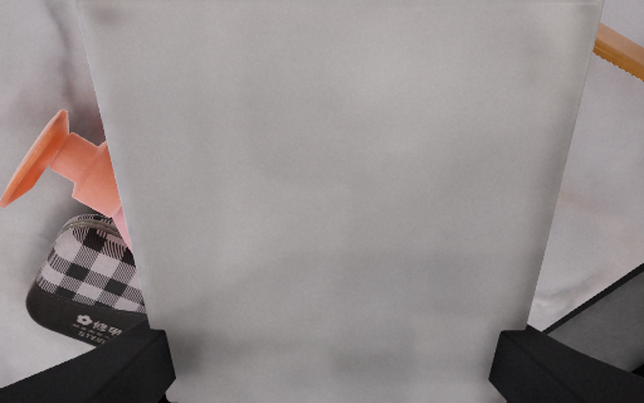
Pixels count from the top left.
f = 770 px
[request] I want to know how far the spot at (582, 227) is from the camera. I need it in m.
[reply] Roughly 0.312 metres.
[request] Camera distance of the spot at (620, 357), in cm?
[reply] Roughly 63.1 centimetres.
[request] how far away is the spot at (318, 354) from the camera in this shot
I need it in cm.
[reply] Roughly 11.5 centimetres.
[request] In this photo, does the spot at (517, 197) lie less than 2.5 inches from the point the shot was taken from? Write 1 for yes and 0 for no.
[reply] 0
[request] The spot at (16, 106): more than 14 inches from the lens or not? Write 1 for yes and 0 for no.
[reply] 0
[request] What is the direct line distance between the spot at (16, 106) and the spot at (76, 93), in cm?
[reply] Roughly 2.3 centimetres.
